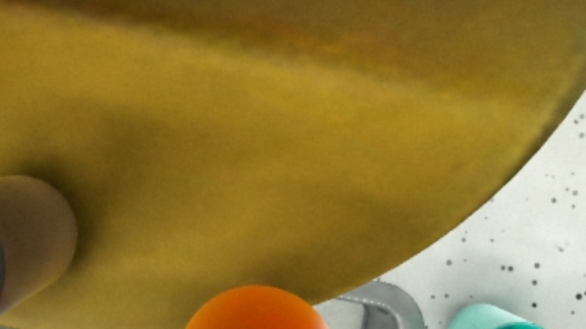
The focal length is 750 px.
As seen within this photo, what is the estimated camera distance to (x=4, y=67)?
175 millimetres

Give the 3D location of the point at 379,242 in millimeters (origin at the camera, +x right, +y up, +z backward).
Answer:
(20, -18, -178)

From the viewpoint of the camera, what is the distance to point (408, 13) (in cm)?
17.7

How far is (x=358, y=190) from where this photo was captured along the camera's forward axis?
178 millimetres

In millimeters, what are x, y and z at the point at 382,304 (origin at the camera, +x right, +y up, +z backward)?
(50, -79, -425)

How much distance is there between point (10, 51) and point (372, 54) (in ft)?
0.28

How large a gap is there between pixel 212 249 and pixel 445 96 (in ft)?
0.22

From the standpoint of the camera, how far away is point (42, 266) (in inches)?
5.81

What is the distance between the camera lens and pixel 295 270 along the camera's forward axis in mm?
178

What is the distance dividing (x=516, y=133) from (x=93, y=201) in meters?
0.10

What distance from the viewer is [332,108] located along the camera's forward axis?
6.98 inches

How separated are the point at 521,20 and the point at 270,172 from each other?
0.225 feet

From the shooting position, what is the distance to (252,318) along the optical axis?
12.4cm

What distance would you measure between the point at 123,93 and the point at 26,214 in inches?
1.71

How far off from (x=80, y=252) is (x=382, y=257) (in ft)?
0.23

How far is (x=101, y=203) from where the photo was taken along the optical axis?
0.18 meters

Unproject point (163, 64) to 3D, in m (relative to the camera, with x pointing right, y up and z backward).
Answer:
(-0.030, 0.024, -0.176)

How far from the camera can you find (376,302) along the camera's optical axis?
42.5 cm
